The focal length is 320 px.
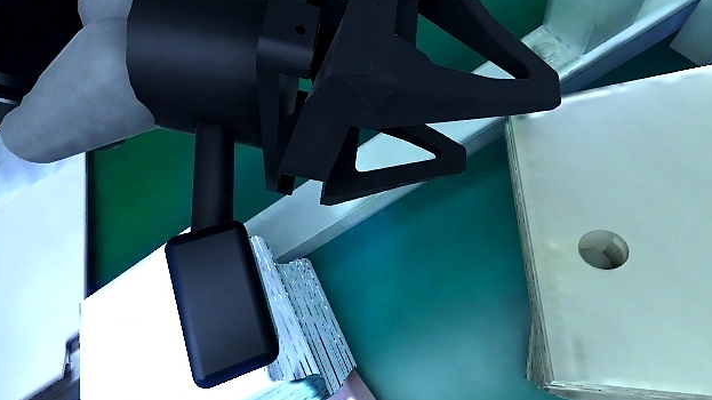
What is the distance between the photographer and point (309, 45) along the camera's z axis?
7.7cm

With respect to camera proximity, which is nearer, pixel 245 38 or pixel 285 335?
pixel 245 38

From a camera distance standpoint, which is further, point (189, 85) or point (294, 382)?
point (294, 382)

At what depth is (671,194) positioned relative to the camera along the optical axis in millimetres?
173

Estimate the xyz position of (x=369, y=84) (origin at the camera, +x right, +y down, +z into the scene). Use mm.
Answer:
(3, -28, 79)

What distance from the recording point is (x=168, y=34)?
96 mm

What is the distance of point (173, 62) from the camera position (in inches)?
3.88

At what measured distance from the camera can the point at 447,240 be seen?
0.938ft

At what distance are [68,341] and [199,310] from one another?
45.4 centimetres

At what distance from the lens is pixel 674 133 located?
7.16 inches

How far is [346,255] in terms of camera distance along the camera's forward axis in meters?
0.314

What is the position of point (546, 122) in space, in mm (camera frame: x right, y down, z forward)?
(116, -47, 206)

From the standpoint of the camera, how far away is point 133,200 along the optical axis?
0.440 m

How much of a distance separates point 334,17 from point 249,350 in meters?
0.118

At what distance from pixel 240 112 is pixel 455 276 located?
227 millimetres

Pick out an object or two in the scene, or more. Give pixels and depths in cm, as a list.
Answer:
- white sheet (5,310): 44.1 cm

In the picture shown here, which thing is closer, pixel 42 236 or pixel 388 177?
pixel 388 177

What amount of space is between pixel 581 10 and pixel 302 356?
1.028 feet
